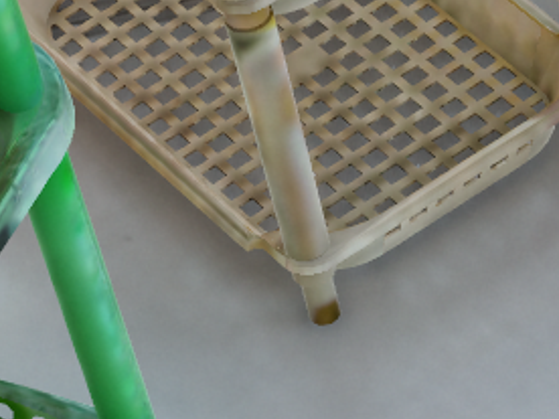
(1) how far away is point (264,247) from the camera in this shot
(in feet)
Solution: 7
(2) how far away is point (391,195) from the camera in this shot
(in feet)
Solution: 7
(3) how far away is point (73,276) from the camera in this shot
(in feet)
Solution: 6
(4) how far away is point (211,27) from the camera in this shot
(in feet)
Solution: 8
